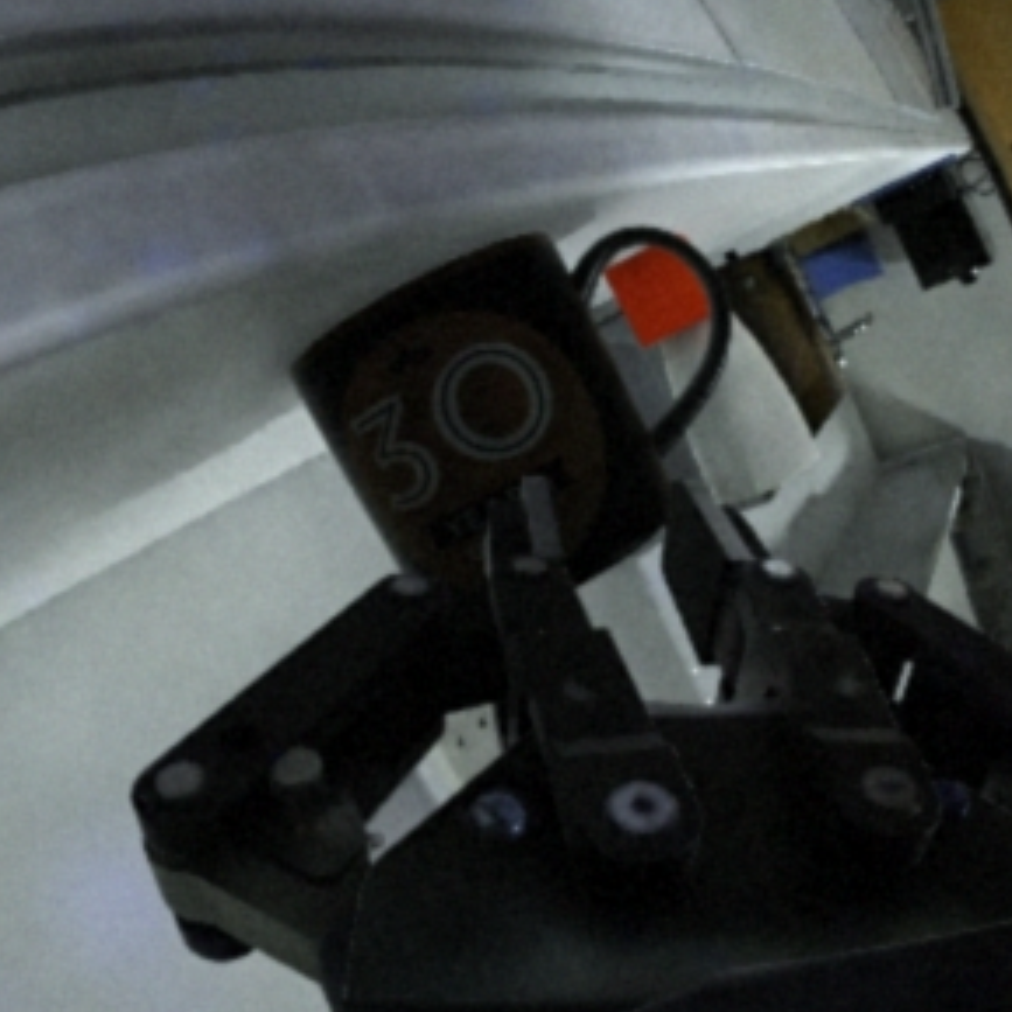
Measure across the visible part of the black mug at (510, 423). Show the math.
Real span ≈ 12.3 cm
Endpoints: (361, 507), (727, 303)
Span in the image = sqrt((727 - 361)^2 + (507 - 303)^2) = 419 px
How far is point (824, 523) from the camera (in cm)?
163.3
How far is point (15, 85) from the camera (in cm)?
12.4
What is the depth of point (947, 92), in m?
1.113
